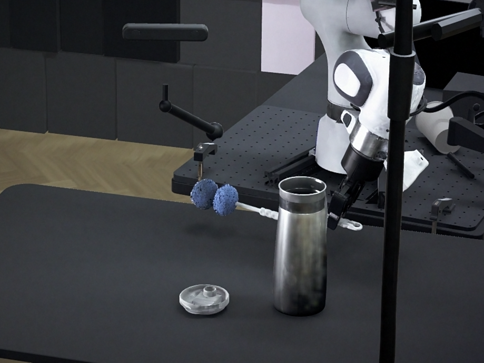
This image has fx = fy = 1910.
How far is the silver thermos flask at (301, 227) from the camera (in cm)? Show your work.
Actual size: about 24.4 cm
Opposite edges: (298, 316), (303, 176)
Size in the image = sqrt((303 - 298)^2 + (316 - 176)^2) = 140 px
Distance from the camera = focal length * actual size / size in the image = 1910 * 24.4 / 140 = 332.9 cm
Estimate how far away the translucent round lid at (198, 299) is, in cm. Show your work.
Actual size: about 8.7 cm
Opposite edges: (179, 299), (228, 299)
Size in the image = 228 - 179 = 49 px
Distance from the camera = focal length * actual size / size in the image = 1910 * 8.7 / 49 = 339.1 cm
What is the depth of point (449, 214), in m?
3.75
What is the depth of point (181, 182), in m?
3.90
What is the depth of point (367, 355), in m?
3.20
